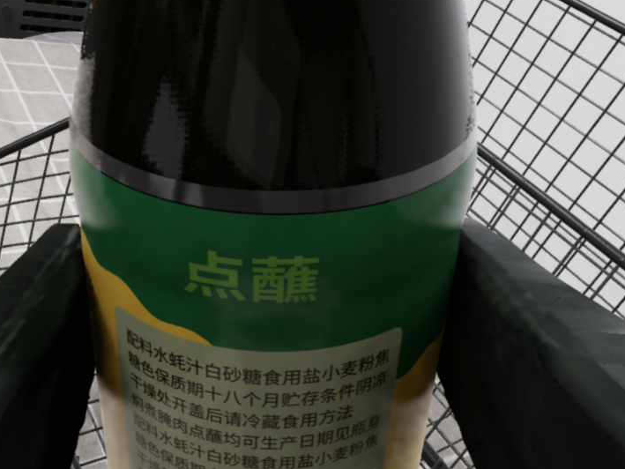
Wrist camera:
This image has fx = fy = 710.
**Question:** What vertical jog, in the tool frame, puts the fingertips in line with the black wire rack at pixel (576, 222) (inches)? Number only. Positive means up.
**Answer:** -1.8

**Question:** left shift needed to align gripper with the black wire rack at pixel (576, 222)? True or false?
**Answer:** false

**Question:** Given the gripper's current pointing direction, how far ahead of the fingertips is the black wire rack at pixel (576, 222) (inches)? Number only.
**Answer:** 3.6

